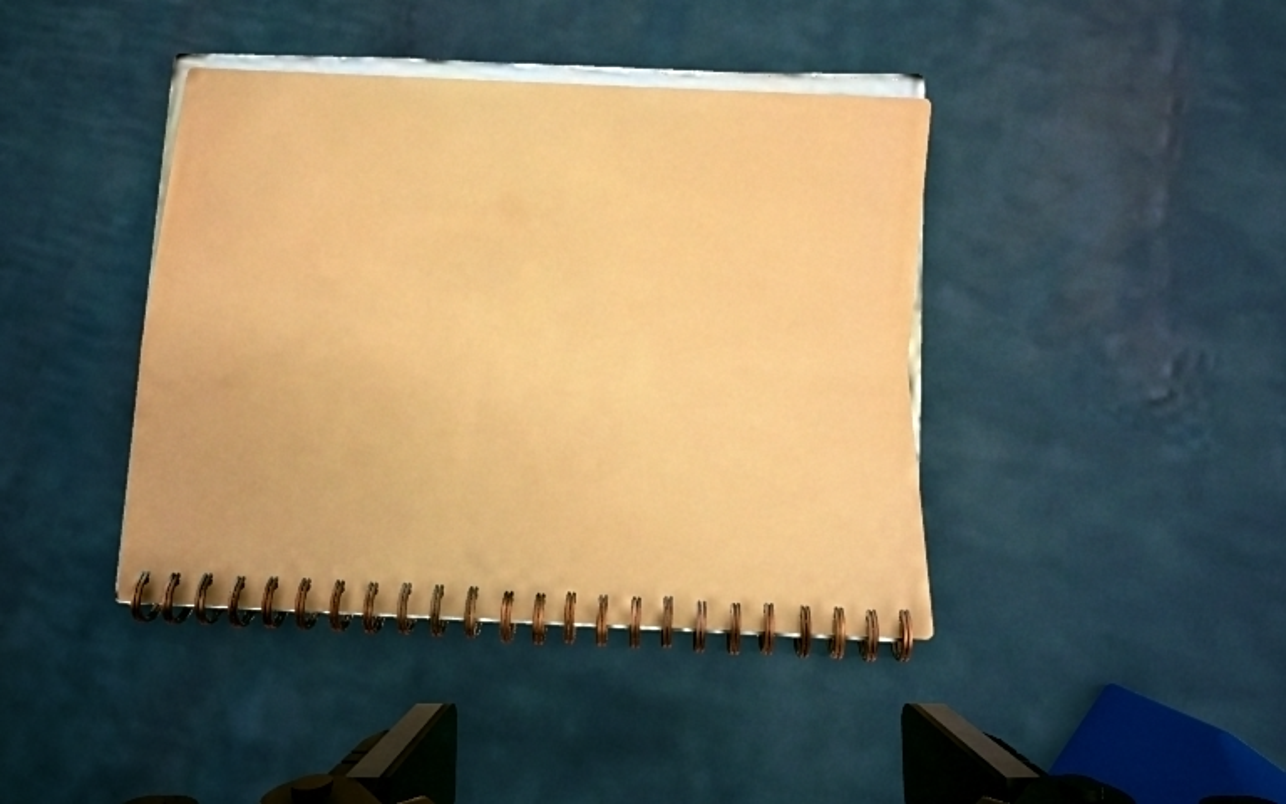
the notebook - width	8.2in
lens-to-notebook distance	7.6in
